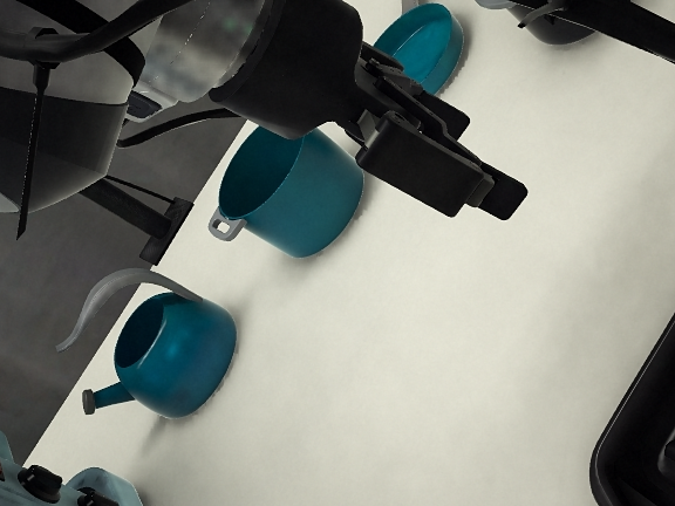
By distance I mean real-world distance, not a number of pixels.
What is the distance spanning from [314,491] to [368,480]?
5.5cm

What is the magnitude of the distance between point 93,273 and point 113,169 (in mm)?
141

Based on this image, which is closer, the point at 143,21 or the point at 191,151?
the point at 143,21

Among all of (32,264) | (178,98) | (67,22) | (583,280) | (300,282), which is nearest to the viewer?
(67,22)

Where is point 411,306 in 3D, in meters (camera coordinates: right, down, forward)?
(0.057, 0.041, 0.741)

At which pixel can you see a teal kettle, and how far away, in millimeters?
[162,356], 862 millimeters

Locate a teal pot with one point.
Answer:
(305,207)

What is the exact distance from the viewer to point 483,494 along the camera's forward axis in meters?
0.599

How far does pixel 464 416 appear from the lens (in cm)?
64.4

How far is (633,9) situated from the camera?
0.824 ft

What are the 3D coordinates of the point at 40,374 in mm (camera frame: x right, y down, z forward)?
(-392, 160, 1307)

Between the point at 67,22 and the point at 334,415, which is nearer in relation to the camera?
the point at 67,22

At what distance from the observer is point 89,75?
1.053 ft

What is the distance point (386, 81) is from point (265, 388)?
400 mm

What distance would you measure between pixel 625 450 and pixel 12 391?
0.976m

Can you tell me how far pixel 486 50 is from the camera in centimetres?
84.0

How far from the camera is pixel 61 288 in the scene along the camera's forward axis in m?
1.277

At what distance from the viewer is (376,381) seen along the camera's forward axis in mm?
727

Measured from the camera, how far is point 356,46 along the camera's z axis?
1.541 feet
